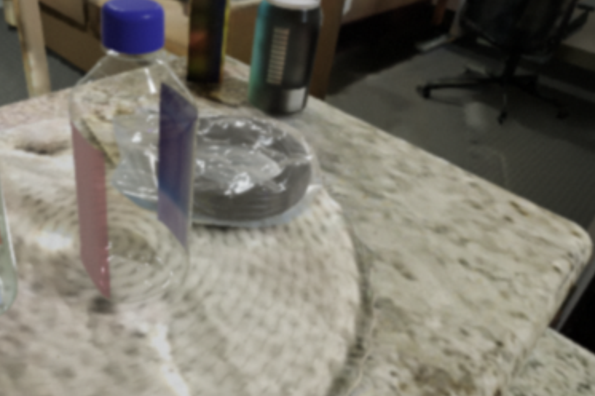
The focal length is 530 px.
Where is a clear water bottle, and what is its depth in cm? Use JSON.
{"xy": [130, 227], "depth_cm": 28.6}
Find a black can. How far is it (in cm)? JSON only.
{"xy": [291, 69], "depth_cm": 52.2}
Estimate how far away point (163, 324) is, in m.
0.315
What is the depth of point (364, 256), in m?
0.383
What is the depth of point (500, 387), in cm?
31.1
